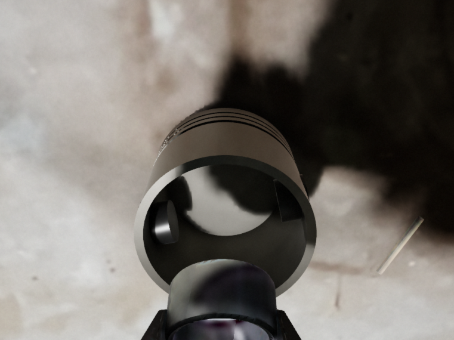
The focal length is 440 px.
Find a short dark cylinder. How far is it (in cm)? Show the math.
Pixel: (208, 302)
Edge pixels: (167, 312), (275, 312)
Apparent size = 275 - 167 = 108 px
Real size ~ 2.7 cm
Distance = focal length * real size / apparent size = 440 * 2.7 / 108 = 11.0 cm
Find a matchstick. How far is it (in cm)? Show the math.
Pixel: (414, 225)
Edge pixels: (378, 273), (421, 217)
Apparent size = sqrt((421 - 378)**2 + (273 - 217)**2) = 71 px
Real size ~ 3.4 cm
Distance = focal length * real size / apparent size = 440 * 3.4 / 71 = 21.1 cm
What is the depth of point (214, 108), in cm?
18.1
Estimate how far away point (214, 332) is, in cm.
12.7
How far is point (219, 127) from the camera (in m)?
0.160
